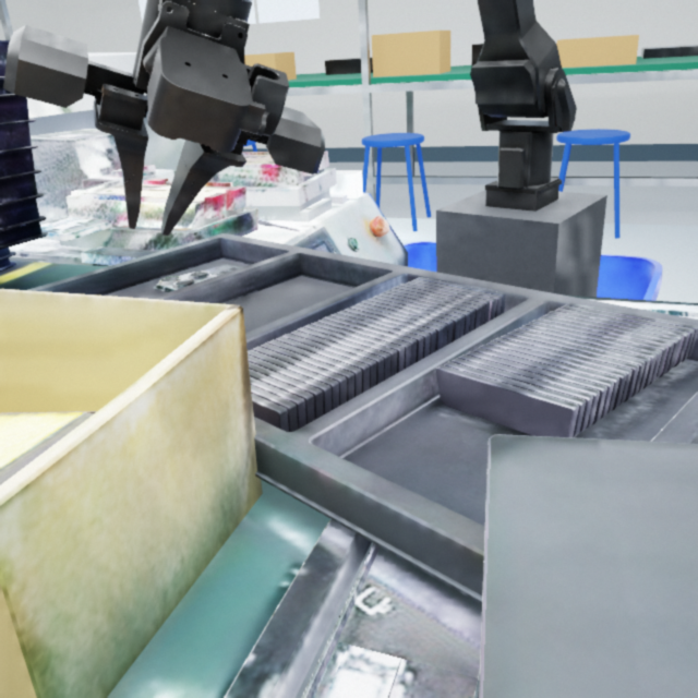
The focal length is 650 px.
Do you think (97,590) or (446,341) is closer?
(97,590)

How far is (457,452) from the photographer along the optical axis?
0.267 meters

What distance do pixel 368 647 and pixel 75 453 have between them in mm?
100

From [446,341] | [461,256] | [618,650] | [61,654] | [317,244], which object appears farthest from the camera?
[317,244]

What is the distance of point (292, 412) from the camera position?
277 millimetres

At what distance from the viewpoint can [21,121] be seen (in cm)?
46.2

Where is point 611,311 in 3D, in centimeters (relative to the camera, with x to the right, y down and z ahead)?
(13.7, -2.0, 33.9)

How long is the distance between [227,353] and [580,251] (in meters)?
0.571

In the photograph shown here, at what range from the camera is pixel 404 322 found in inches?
13.83

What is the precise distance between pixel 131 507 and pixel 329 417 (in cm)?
9.9

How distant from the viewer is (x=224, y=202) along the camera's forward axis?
704 millimetres

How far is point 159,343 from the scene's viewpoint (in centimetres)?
26.0

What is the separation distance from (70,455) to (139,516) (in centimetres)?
4.0

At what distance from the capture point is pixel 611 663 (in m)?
0.099

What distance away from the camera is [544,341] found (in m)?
0.312

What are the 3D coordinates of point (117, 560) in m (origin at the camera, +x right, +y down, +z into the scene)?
(-0.067, 0.061, 0.187)

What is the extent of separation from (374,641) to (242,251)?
41.7cm

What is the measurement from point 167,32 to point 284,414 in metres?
0.223

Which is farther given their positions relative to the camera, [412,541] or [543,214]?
[543,214]

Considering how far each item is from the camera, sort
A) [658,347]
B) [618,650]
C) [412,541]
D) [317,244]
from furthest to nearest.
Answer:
[317,244]
[658,347]
[412,541]
[618,650]

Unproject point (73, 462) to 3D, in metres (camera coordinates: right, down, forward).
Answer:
(-0.069, 0.029, 0.164)

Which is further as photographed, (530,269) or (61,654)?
(530,269)

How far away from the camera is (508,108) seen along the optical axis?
2.163 ft
